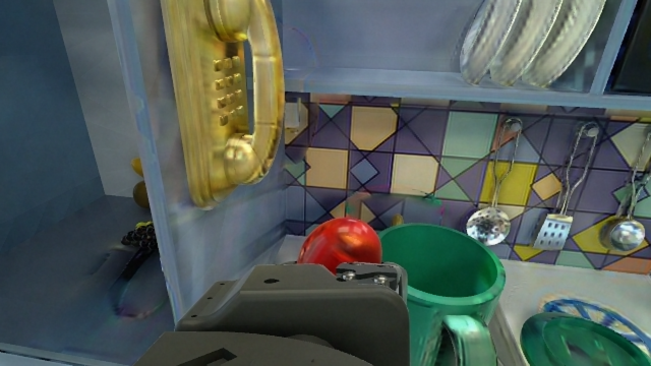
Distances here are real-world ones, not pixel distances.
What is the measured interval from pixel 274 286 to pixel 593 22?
0.259m

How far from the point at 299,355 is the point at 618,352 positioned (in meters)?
0.347

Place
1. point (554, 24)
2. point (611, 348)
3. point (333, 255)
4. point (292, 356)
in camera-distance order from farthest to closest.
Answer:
point (611, 348), point (554, 24), point (333, 255), point (292, 356)

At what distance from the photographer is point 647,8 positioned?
208 mm

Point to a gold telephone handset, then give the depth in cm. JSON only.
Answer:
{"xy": [244, 19], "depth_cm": 17.7}

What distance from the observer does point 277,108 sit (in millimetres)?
200

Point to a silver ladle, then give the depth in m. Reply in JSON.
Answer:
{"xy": [619, 237], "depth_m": 0.371}

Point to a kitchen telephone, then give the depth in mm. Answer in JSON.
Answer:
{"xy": [198, 73], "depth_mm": 175}

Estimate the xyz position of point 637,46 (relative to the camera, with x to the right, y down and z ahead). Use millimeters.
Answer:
(202, -89, 217)

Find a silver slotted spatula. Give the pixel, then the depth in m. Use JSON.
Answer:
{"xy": [555, 230], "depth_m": 0.370}

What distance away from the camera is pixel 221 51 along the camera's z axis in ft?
0.637

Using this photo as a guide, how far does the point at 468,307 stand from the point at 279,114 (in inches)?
6.78

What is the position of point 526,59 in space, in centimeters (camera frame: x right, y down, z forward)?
(14.1, -8.7, 23.5)

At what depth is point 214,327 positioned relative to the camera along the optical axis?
3.54 inches

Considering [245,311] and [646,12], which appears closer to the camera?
[245,311]

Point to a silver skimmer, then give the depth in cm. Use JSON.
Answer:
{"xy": [482, 228], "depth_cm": 39.2}

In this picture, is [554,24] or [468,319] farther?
[554,24]

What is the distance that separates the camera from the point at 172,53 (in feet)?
0.544

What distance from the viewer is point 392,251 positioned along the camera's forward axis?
30.3 centimetres

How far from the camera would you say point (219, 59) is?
0.190 metres

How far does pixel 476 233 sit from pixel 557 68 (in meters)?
0.210

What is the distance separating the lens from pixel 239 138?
21.4cm
